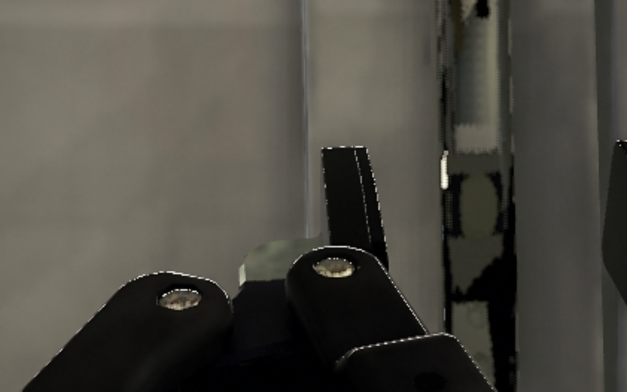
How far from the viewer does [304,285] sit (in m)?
0.123

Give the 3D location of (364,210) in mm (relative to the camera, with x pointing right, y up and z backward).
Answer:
(7, -2, -147)

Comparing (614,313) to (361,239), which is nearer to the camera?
(361,239)

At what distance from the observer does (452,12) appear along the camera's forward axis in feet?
0.584

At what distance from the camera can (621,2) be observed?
0.688ft

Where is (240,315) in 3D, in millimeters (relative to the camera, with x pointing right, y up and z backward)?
(-9, -14, -128)

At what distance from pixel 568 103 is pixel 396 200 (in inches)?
1.48

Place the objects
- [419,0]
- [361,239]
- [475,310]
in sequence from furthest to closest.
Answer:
[419,0] > [475,310] > [361,239]

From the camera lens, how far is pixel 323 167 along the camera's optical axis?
160mm

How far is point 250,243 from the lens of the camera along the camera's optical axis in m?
0.214

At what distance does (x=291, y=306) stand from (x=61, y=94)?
0.105 metres

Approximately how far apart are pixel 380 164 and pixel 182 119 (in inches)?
1.59

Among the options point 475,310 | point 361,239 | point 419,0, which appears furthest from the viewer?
point 419,0

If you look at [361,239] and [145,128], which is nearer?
[361,239]

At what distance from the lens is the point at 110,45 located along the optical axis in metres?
0.213

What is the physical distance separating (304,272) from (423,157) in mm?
87

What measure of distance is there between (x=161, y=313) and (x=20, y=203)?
10.4cm

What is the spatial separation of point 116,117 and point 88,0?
2.4 centimetres

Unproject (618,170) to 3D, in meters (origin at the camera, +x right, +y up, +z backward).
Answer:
(0.047, 0.004, -0.168)

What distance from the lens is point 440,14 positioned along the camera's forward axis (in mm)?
178

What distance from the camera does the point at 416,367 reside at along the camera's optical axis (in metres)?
0.102

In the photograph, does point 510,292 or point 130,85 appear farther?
point 130,85

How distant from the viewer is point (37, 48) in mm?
213
